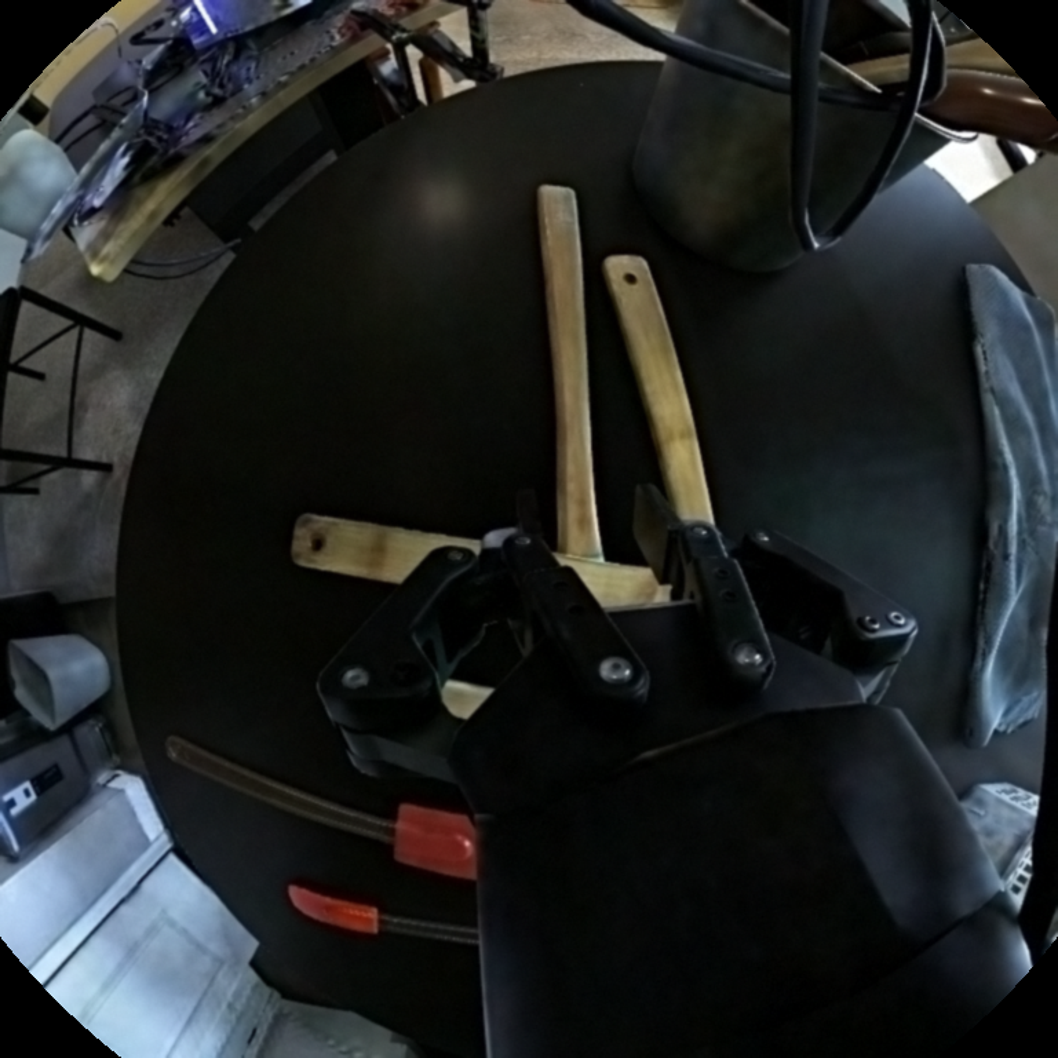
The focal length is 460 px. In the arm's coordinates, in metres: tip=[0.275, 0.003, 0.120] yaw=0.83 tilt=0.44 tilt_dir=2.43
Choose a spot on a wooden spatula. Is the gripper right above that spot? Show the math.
Wooden spatula: pixel (667, 402)
Spot straight below the gripper: (571, 509)
Offset right in the picture ~ 0.051 m
Offset up in the picture ~ 0.051 m
Picture right, in the arm's axes = (cos(yaw), sin(yaw)) = (cos(0.83), sin(0.83)) = (0.675, 0.738)
Picture up, in the arm's axes = (-sin(yaw), cos(yaw)) = (-0.738, 0.675)
Move = offset right * picture right + offset up * picture up = 0.051 * (0.675, 0.738) + 0.051 * (-0.738, 0.675) = (-0.003, 0.072) m
New position = tip + move = (0.275, 0.003) + (-0.003, 0.072) = (0.272, 0.075) m
Distance to move = sqrt((-0.003)**2 + 0.072**2) = 0.072 m
Lined up (within 0.02 m)? 0.072 >= 0.02, so no
